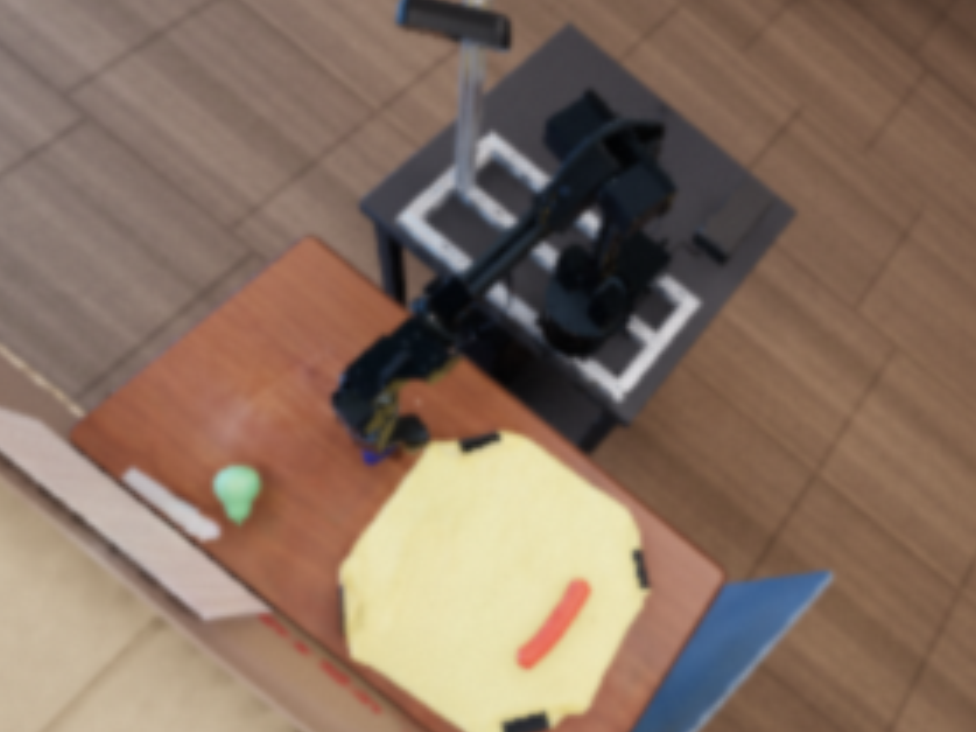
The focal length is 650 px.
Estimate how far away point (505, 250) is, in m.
0.519
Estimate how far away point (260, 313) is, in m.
0.737
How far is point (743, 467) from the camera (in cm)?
169.5
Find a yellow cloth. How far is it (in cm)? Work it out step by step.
Location: (501, 499)
Edges: (416, 700), (580, 479)
Span in pixels = sqrt((580 - 416)**2 + (700 - 479)**2) = 275 px
True span ~ 29.4 cm
Depth = focal length * true span / span in pixels = 650 * 29.4 / 275 = 69.5 cm
